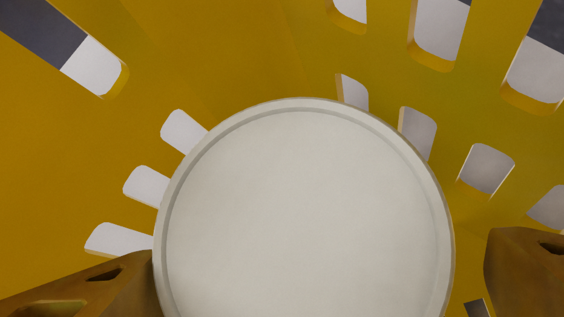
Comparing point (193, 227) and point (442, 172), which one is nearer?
point (193, 227)

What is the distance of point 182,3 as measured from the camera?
3.56 inches

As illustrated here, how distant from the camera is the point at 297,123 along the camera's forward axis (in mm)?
85

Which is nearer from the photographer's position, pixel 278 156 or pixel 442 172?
pixel 278 156

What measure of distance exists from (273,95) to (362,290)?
6.1 centimetres

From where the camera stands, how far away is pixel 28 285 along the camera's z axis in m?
0.095

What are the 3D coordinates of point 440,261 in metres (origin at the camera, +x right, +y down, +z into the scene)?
(0.025, 0.016, 0.073)

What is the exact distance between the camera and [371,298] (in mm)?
75

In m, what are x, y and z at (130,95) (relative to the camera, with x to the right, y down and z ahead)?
(-0.031, -0.013, 0.094)

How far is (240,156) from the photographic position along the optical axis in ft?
0.283

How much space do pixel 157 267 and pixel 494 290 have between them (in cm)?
6.5

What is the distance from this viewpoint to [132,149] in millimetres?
101

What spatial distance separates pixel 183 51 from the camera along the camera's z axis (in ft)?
0.324

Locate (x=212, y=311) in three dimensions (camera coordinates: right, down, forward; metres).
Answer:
(-0.012, 0.027, 0.081)

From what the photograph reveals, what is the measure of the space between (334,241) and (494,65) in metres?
0.038

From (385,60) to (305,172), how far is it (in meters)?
0.025

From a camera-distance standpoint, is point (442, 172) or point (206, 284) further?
point (442, 172)

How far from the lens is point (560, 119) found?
0.225 feet

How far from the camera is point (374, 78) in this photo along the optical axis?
0.090 metres

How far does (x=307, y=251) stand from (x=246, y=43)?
50 mm

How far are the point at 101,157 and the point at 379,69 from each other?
0.060m
